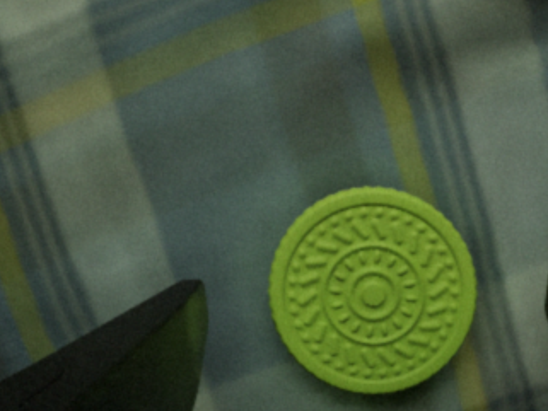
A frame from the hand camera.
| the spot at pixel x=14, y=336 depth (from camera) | 0.13 m |
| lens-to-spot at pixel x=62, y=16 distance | 0.12 m |
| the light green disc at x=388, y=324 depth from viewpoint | 0.12 m |
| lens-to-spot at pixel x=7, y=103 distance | 0.13 m |
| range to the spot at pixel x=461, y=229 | 0.12 m |
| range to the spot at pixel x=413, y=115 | 0.12 m |
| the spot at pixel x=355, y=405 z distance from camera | 0.13 m |
